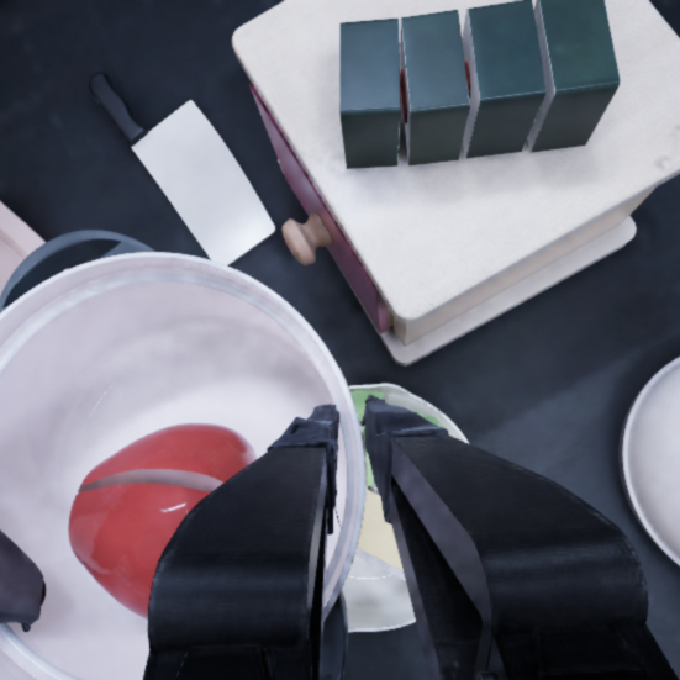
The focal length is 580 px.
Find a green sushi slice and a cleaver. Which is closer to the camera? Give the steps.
Green sushi slice: at (428, 69), depth ≈ 19.2 cm
Cleaver: at (177, 153), depth ≈ 35.7 cm
Depths: 19.2 < 35.7
Answer: green sushi slice
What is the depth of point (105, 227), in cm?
36.1
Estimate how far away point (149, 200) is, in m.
0.360
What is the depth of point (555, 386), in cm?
31.1
